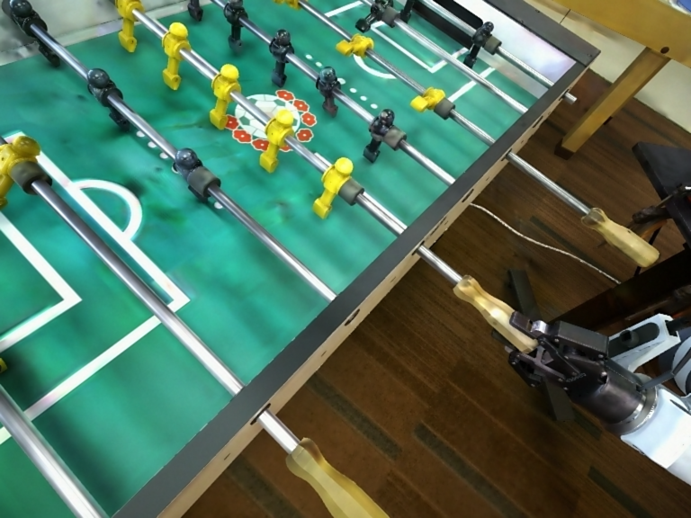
1. Depth reading at the goalie rod at pixel x=44, y=451? (Unit: centimetres) A rough figure will do. Just the number.
33
2. what is distance of the spot at pixel x=210, y=495 to the camera
(Unit: centimetres) A rough figure will do. Just the number.
102
3. Roughly how far is the goalie rod at pixel x=44, y=451 from the spot at pixel x=661, y=485 in the actual scene? (Unit: centimetres) A rough figure will do. Just the number.
178
4. the spot at pixel x=174, y=274 vs the spot at pixel x=354, y=440, which is further away
spot at pixel x=354, y=440
5. Between the spot at pixel x=240, y=256 and the spot at pixel x=114, y=13, how much farther out is the latter? (Unit: centimetres) A rough figure will do. Just the number.
15
